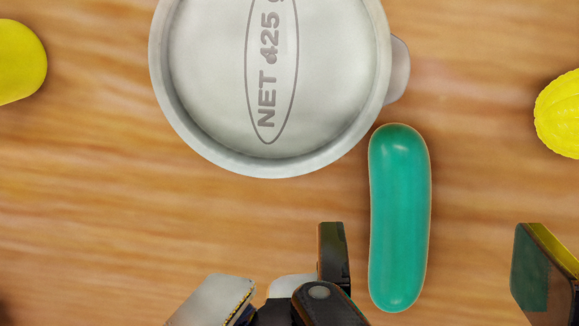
What is the longest dimension of the green cucumber toy at 392,258? A rough figure will do.
Answer:
Judging from the image, the green cucumber toy at 392,258 is about 7 centimetres long.
how wide would u say the green cucumber toy at 392,258 is
A rough figure will do.
Answer:
The green cucumber toy at 392,258 has a width of 2 centimetres.
